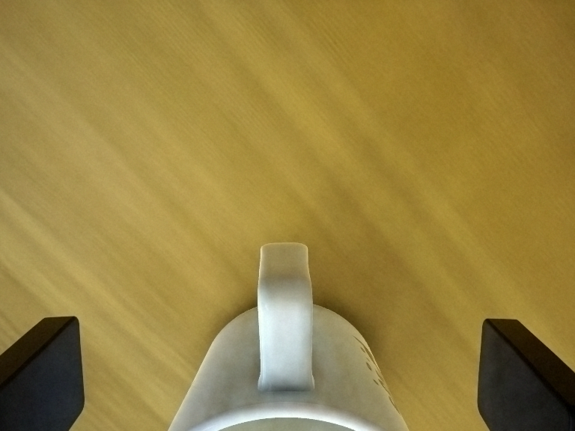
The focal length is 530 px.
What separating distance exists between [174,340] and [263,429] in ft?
0.189

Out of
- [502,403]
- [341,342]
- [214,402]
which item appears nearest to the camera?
[502,403]

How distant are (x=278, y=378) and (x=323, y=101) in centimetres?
11.0

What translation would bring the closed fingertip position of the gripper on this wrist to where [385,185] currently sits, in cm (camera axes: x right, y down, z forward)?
(4.3, -4.2, 9.5)

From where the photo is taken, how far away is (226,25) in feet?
0.666

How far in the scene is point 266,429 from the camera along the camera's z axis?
0.802ft

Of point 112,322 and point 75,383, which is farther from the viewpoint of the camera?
point 112,322

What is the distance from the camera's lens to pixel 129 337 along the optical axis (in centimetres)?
24.4

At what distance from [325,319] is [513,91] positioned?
117mm

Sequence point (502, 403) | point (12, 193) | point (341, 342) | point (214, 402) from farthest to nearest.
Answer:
point (12, 193), point (341, 342), point (214, 402), point (502, 403)

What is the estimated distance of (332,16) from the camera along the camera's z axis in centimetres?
20.2

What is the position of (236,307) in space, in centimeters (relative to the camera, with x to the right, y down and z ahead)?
(-2.3, 4.1, 23.9)

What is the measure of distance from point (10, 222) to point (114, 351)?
0.240 ft

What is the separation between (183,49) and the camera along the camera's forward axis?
0.675 feet

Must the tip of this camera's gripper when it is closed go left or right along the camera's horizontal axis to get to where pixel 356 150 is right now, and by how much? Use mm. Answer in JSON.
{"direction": "right", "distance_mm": 30}

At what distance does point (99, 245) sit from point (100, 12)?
95mm

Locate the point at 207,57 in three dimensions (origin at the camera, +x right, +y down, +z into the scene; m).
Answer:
(-0.031, -0.061, 0.207)

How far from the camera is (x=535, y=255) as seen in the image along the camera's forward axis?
23.0cm

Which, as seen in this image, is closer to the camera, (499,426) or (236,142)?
(499,426)

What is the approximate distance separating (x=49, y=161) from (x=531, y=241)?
205mm

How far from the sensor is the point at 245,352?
0.187 m

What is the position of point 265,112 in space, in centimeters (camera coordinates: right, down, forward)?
(-0.9, -4.1, 21.3)

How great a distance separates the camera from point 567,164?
21.8 centimetres

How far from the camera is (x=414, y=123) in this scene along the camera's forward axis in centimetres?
21.4

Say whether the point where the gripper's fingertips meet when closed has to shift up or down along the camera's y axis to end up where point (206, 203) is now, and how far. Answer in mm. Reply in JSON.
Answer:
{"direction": "up", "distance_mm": 34}

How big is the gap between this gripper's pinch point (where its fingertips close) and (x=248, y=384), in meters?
0.044

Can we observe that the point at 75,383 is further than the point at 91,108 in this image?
No
